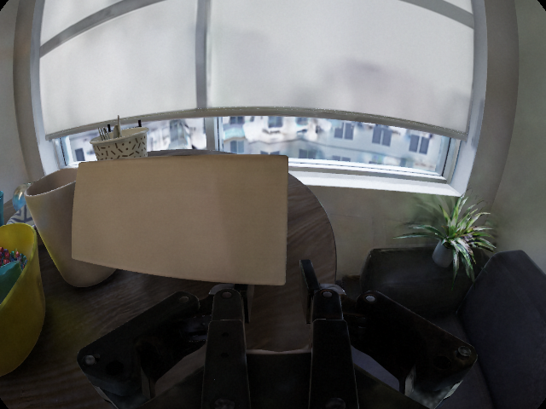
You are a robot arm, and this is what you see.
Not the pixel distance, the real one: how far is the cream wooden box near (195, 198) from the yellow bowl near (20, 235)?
226 mm

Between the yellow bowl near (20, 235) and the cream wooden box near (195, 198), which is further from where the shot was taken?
the yellow bowl

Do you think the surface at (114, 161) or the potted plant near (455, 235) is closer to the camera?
the surface at (114, 161)

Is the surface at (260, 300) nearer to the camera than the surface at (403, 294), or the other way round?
the surface at (260, 300)

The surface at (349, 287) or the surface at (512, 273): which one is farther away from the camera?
the surface at (349, 287)

